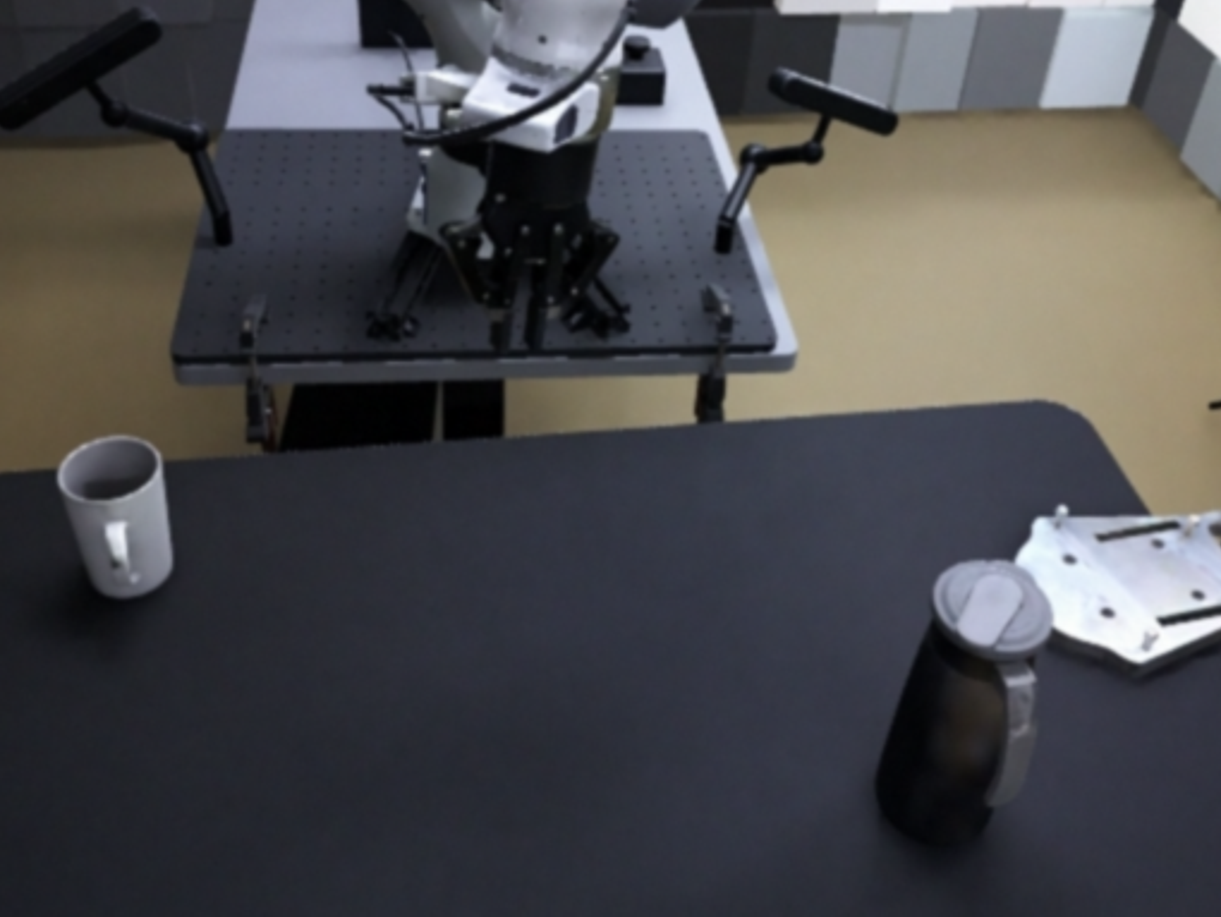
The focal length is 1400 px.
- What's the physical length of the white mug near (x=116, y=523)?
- 14.6 centimeters
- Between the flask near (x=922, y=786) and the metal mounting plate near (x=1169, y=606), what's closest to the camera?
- The flask
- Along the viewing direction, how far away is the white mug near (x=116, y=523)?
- 118.7 centimeters
